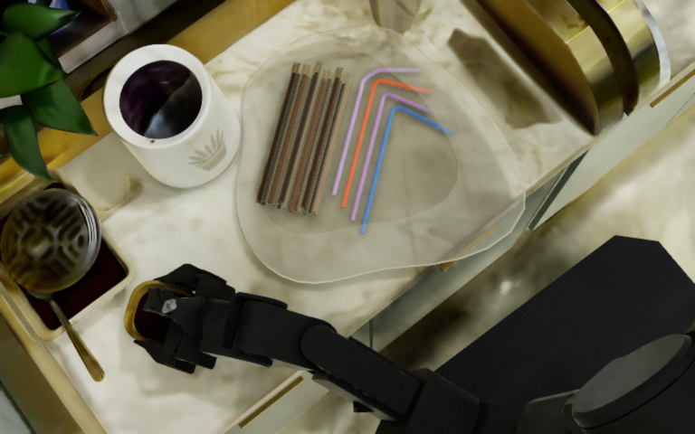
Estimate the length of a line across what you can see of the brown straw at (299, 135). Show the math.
Actual size ≈ 20.0 cm
Edges: (281, 202), (319, 62)
Apparent size = √((319 − 281)² + (202 − 62)²) = 145 px
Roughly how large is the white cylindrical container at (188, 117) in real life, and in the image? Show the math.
Actual size ≈ 20.0 cm
Edges: (123, 57), (223, 173)
Apparent size = √((223 − 123)² + (173 − 57)²) = 153 px
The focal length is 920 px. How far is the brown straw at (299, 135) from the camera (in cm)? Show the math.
Distance = focal length × actual size ÷ apparent size = 920 × 20.0 ÷ 145 = 126.9 cm
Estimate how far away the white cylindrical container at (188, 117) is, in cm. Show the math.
Distance = focal length × actual size ÷ apparent size = 920 × 20.0 ÷ 153 = 120.3 cm
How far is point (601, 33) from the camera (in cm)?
118.3
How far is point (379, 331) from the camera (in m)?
1.637
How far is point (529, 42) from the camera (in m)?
1.216
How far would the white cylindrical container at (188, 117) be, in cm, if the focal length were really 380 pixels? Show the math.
Distance = focal length × actual size ÷ apparent size = 380 × 20.0 ÷ 153 = 49.7 cm
